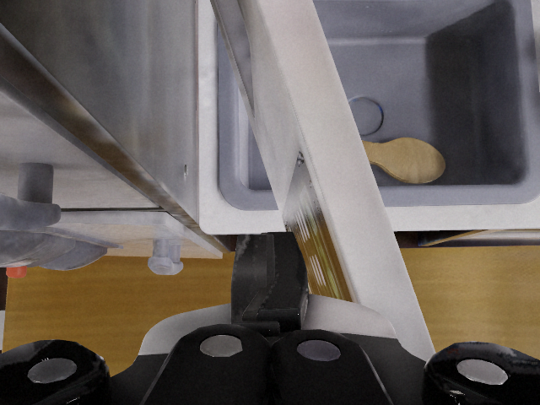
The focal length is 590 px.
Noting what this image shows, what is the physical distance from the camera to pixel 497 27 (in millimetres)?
503

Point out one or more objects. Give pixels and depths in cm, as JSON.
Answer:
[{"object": "wooden spoon", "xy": [426, 164], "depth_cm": 52.5}]

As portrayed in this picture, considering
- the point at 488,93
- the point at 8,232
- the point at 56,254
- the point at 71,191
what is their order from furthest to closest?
1. the point at 488,93
2. the point at 56,254
3. the point at 8,232
4. the point at 71,191

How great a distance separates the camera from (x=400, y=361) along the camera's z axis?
0.238 feet

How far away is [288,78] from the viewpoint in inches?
4.01

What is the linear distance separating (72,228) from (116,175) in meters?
0.180

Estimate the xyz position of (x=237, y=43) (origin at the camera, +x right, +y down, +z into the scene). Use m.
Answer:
(-0.012, -0.059, 0.220)

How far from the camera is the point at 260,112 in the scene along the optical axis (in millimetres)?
178

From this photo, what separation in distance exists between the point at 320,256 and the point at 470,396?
0.079 m

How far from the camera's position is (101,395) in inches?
2.46

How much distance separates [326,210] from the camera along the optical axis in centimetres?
10.0

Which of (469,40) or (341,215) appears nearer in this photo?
(341,215)

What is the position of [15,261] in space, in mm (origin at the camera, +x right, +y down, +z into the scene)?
(-189, 44, 440)

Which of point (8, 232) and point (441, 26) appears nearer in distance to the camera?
point (8, 232)

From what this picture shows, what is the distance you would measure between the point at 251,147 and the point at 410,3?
181mm

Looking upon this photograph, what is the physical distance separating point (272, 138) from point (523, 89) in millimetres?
369

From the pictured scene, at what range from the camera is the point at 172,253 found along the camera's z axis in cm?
57.4

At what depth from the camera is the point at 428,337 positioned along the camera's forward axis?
97 millimetres
